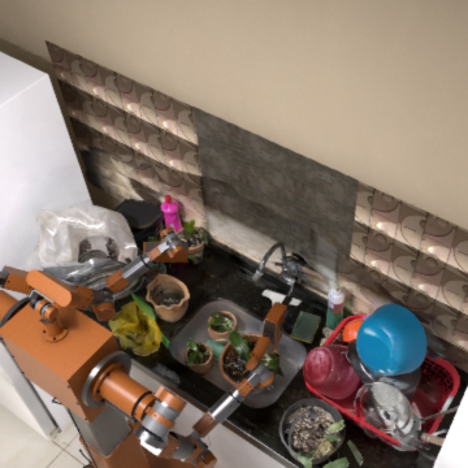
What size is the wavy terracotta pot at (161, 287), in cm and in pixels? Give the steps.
Physical size ≈ 17.7 cm
Edge pixels: (156, 277), (183, 316)
Size in pixels = √((183 − 156)² + (316 − 277)²) = 47 px
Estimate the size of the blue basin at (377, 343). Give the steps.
Physical size ≈ 22.3 cm
Edge pixels: (391, 304), (391, 375)
Size in pixels = 375 − 304 = 71 px
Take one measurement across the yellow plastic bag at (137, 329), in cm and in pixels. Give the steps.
Physical size ≈ 14.3 cm
Edge pixels: (122, 345), (150, 317)
Size in pixels = √((150 − 122)² + (345 − 317)²) = 40 px
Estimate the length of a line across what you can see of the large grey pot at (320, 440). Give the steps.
Physical size ≈ 20.8 cm
Edge pixels: (279, 433), (345, 433)
Size in pixels = 345 − 279 = 66 px
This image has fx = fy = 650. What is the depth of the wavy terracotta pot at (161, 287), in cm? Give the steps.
Distance = focal length × physical size ÷ size in pixels = 650 × 17.7 ÷ 47 = 244.8 cm
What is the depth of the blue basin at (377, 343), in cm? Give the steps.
Distance = focal length × physical size ÷ size in pixels = 650 × 22.3 ÷ 71 = 204.2 cm
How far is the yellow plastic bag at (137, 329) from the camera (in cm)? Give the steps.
Distance = focal length × physical size ÷ size in pixels = 650 × 14.3 ÷ 40 = 232.4 cm
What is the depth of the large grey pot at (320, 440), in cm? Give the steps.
Distance = focal length × physical size ÷ size in pixels = 650 × 20.8 ÷ 66 = 204.8 cm
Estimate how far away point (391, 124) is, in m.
1.739
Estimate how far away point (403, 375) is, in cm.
212.9
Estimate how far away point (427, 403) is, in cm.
222.9
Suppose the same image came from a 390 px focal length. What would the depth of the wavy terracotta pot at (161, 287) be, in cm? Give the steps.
Distance = focal length × physical size ÷ size in pixels = 390 × 17.7 ÷ 47 = 146.9 cm
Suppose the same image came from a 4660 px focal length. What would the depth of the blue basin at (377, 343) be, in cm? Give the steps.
Distance = focal length × physical size ÷ size in pixels = 4660 × 22.3 ÷ 71 = 1463.6 cm
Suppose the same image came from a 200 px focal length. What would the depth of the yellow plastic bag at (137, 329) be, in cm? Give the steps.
Distance = focal length × physical size ÷ size in pixels = 200 × 14.3 ÷ 40 = 71.5 cm
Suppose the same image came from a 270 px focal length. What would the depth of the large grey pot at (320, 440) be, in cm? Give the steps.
Distance = focal length × physical size ÷ size in pixels = 270 × 20.8 ÷ 66 = 85.1 cm
